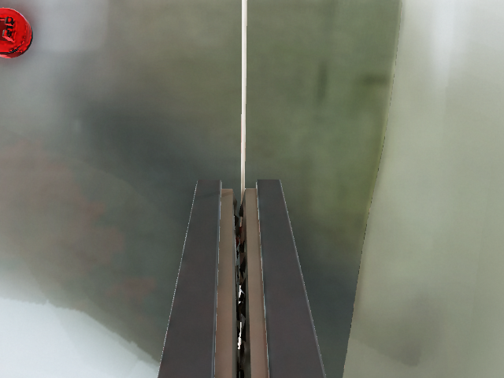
Operator: Moving forward 4 centimetres along where it's aimed, does the hand stay short of the short red cylinder @ <19, 43>? (Y/N)
Robot: Y.
Operator: aim check on the short red cylinder @ <19, 43>, tolerance 2.6 centimetres
(Y/N)
Robot: N.
